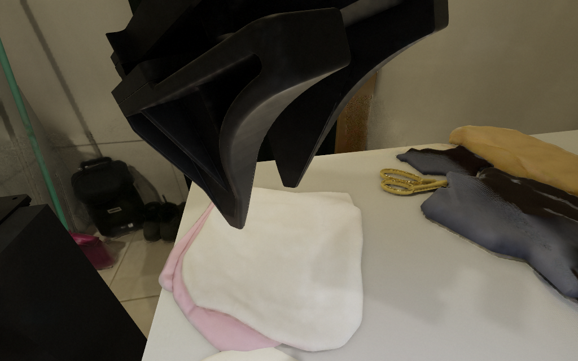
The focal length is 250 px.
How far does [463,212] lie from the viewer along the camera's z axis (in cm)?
29.1

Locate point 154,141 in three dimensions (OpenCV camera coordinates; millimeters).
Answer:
(-62, -18, 113)

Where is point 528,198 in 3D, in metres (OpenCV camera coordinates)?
(0.302, 0.022, 0.311)

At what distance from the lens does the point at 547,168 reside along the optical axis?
36.4 centimetres

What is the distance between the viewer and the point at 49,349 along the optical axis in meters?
0.333

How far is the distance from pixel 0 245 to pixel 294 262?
1.169 ft

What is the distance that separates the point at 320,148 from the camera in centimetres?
118.1

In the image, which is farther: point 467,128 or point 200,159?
point 467,128

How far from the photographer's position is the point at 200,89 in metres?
0.067

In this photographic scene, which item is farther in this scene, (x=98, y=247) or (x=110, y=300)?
(x=98, y=247)

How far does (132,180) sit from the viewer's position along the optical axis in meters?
1.268

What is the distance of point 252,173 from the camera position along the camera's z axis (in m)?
0.099

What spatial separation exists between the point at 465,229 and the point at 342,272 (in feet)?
0.515

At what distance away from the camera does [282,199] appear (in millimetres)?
326

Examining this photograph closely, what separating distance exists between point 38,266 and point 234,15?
17.27 inches

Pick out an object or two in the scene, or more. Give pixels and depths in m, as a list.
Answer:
- pink broom [98,260]: 1.128 m
- black bag [104,180]: 1.159 m
- black boot [170,234]: 1.266 m
- dark cloth [549,233]: 0.263 m

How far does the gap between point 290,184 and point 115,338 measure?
0.547 metres

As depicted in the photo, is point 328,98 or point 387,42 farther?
point 328,98
